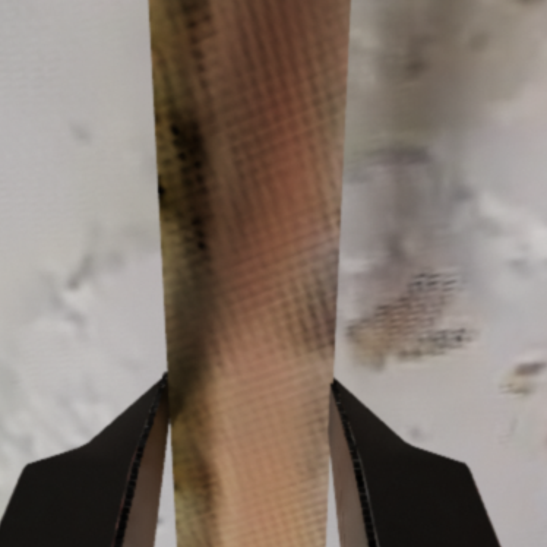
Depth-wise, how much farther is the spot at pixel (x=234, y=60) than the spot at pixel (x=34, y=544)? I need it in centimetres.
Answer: 2.1 centimeters
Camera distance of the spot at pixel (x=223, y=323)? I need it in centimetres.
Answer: 11.2 centimeters
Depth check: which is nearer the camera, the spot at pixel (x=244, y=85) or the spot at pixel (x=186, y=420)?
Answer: the spot at pixel (x=244, y=85)
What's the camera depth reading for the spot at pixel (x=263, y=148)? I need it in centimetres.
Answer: 10.1 centimeters
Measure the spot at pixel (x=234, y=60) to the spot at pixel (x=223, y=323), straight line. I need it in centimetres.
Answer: 3.4 centimeters
